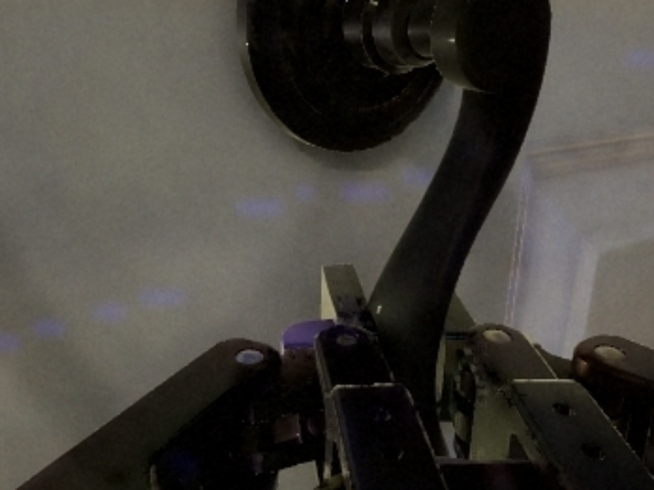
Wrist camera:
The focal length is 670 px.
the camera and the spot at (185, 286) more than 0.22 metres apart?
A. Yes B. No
B.
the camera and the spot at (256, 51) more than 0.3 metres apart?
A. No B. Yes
A.
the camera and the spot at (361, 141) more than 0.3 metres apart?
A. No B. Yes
A.
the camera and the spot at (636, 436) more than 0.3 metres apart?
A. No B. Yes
A.
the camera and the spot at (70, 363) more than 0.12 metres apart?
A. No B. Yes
B.
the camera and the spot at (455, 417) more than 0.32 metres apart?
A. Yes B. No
B.
